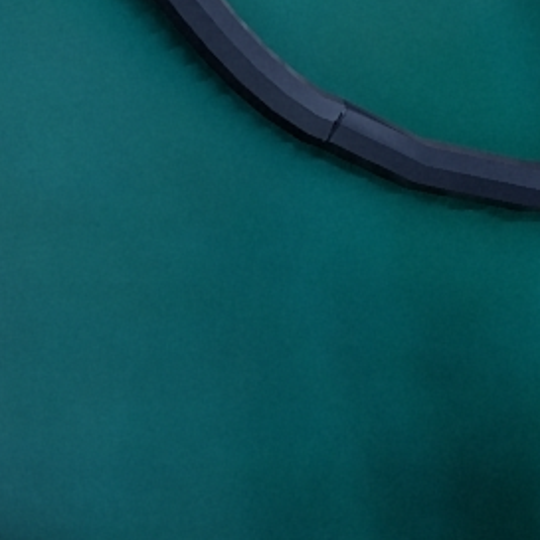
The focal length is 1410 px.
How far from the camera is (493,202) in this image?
7.42 inches

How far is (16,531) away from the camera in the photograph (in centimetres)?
14.1

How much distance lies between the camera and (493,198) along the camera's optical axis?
187mm

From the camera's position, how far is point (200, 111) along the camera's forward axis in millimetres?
172

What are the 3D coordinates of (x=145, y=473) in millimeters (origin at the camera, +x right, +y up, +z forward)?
(-13, -22, 151)

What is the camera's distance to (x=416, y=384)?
17.4cm

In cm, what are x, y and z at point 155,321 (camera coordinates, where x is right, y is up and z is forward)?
(-1.3, -0.6, 15.8)

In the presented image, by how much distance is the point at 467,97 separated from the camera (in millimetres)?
197

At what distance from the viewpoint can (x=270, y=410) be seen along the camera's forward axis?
162mm

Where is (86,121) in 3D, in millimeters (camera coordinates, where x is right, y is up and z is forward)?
(-21, 17, 163)

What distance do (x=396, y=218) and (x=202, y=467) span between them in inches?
1.81

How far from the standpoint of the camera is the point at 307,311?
6.68 inches

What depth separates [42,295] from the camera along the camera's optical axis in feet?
0.50
